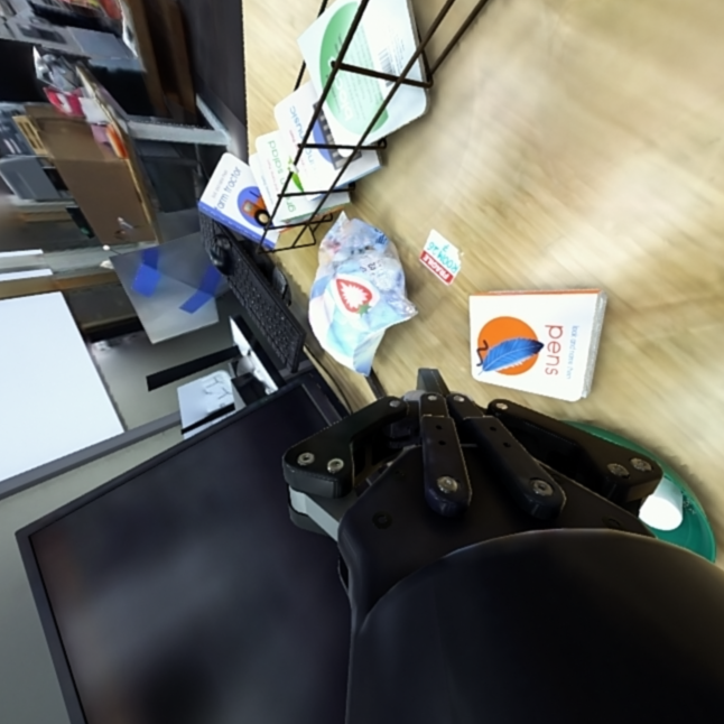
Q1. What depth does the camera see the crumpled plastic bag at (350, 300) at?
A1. ~0.299 m

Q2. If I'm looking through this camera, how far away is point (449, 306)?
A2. ~0.310 m

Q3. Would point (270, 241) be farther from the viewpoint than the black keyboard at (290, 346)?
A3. no

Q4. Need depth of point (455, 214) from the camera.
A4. ~0.271 m

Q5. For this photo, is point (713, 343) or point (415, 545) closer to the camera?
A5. point (415, 545)

